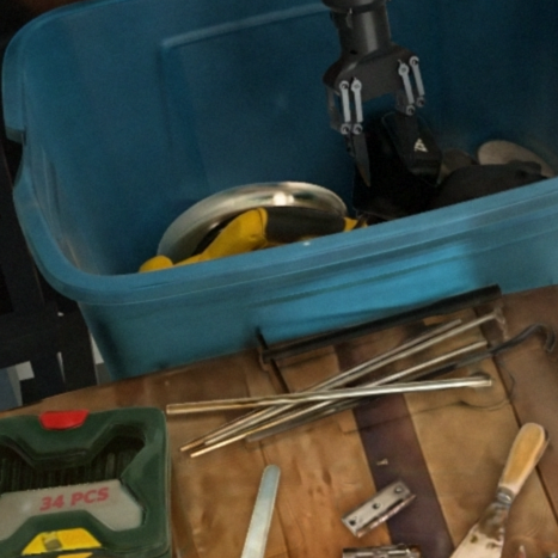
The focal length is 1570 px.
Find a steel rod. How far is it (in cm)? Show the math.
Pixel: (304, 399)
Endpoints: (166, 409), (490, 380)
Size in pixels = √((490 − 166)² + (409 − 380)²) = 325 px
True size ≈ 29.0 cm
Distance from the camera = focal length × true size / size in pixels = 1570 × 29.0 / 325 = 140.1 cm
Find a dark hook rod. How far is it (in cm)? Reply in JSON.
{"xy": [465, 360], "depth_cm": 143.9}
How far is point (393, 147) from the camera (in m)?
1.835
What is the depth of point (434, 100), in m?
1.899
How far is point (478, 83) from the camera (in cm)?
191.0
